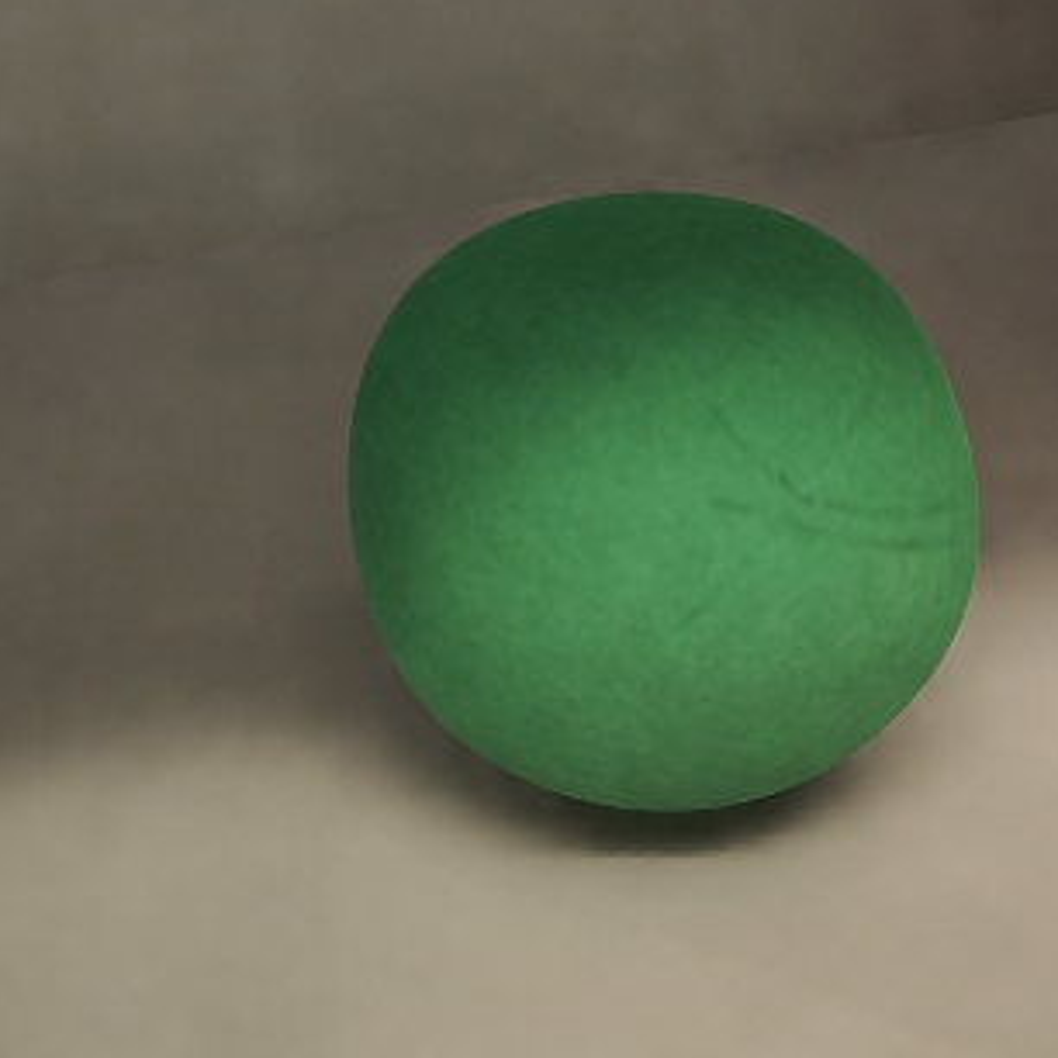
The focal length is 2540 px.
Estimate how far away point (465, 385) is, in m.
0.235
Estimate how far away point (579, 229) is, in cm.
24.3
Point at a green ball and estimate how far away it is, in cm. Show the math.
Position in the image: (551, 471)
Edge pixels: (350, 501), (978, 501)
Size in the image = 978 - 350 = 628 px
Physical size ≈ 6.0 cm
Distance from the camera = focal length * physical size / size in the image = 2540 * 6.0 / 628 = 24.3 cm
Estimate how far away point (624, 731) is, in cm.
23.6
